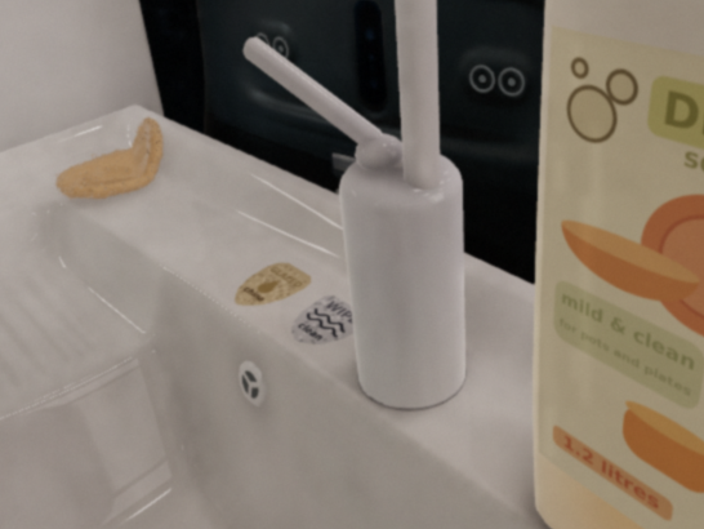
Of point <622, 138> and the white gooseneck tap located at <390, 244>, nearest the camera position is point <622, 138>.
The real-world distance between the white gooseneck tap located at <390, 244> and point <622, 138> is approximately 142 mm.
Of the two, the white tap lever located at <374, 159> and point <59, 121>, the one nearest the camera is the white tap lever located at <374, 159>.
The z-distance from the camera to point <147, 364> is 534 mm.
